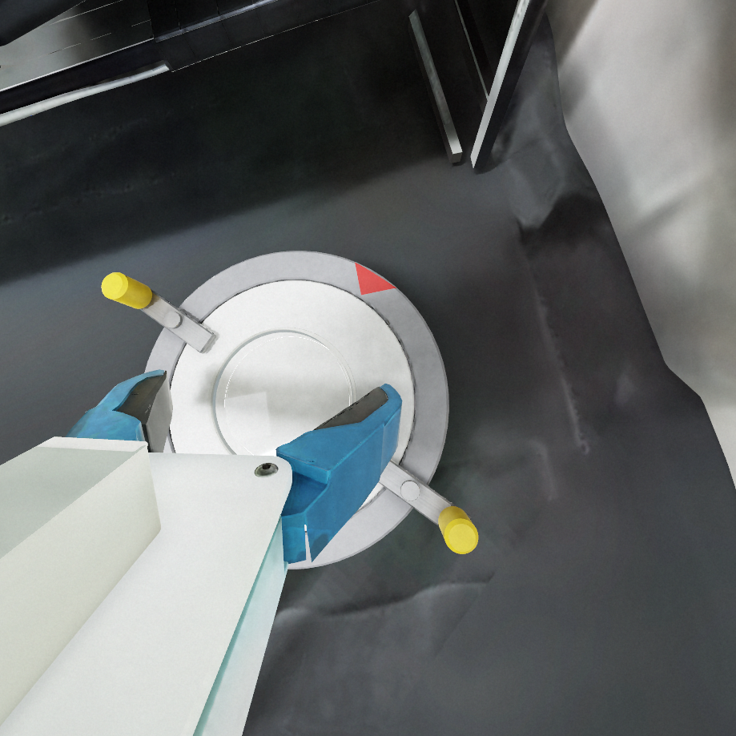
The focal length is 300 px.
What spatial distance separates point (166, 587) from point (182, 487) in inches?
1.29

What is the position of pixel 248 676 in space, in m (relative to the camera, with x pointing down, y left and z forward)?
(0.065, 0.025, 0.064)

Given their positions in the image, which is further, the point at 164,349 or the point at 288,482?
the point at 164,349

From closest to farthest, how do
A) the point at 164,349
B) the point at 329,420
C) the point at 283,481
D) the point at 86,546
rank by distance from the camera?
the point at 86,546 < the point at 283,481 < the point at 329,420 < the point at 164,349

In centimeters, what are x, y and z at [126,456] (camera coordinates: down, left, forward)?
(1.8, 4.9, 6.1)

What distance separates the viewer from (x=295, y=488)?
0.099 meters

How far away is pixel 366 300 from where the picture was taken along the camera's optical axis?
0.693 ft

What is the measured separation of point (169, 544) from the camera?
72 millimetres

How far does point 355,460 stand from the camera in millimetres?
115

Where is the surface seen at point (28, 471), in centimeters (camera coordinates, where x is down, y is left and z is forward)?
(1.9, 6.3, 5.7)

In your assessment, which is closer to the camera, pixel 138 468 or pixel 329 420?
pixel 138 468

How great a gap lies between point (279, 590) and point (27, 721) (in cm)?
5.0

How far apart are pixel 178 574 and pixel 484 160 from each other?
342 mm

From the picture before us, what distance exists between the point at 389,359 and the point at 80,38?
219 mm

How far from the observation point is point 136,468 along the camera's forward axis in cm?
6.4

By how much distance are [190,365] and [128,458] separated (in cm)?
17.2

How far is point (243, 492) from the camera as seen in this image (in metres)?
0.090

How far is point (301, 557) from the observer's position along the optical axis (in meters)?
0.097

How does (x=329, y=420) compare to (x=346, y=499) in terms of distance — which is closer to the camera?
(x=346, y=499)

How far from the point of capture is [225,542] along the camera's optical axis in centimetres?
7.3

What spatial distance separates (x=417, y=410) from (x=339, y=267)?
113mm

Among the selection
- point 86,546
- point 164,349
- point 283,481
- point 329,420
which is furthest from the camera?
point 164,349

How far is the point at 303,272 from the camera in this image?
216 mm
